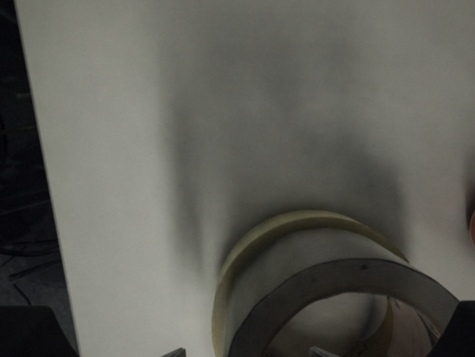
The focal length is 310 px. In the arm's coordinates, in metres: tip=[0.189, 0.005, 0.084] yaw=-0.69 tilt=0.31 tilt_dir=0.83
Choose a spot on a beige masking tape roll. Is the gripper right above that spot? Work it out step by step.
Beige masking tape roll: pixel (285, 225)
Going straight down, the gripper lands at: (245, 330)
Gap right in the picture ≈ 0.022 m
Gap up in the picture ≈ 0.055 m
Picture right, in the arm's axes = (cos(yaw), sin(yaw)) = (cos(-0.69), sin(-0.69)) = (0.771, -0.637)
Picture up, in the arm's axes = (-sin(yaw), cos(yaw)) = (0.637, 0.771)
Move = gap right × picture right + gap up × picture up = 0.022 × (0.771, -0.637) + 0.055 × (0.637, 0.771) = (0.052, 0.028) m
Target = tip + move = (0.189, 0.005) + (0.052, 0.028) = (0.241, 0.033) m
Length of the move = √(0.052² + 0.028²) = 0.059 m
Lined up (within 0.02 m)? 0.059 ≥ 0.02, so no
